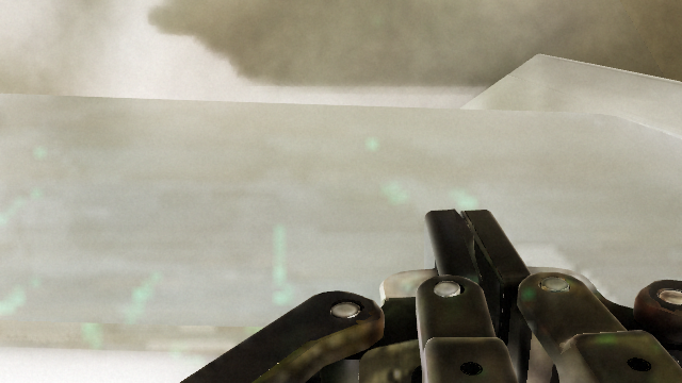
Q1. If you stretched a string from the surface at (663, 284) straight to the surface at (222, 102), how long would it be?
A1. 45.3 centimeters

Q2. Which is further into the scene, the surface at (106, 78) or the surface at (163, 313)?
A2. the surface at (106, 78)

Q3. Determine the distance from the surface at (645, 254) to the surface at (489, 347).
A3. 13.9 centimeters

Q4. Camera distance of the surface at (645, 254)?
A4. 21.7 centimeters

Q5. Kindly provide the distance between the surface at (163, 313) and the surface at (106, 78).
A5. 83.6 centimeters

Q6. Between the surface at (489, 347) and the surface at (636, 305), which is at greater depth?
A6. the surface at (636, 305)

Q7. How far does the camera sit from the surface at (222, 102)?
A7. 54.2 centimeters

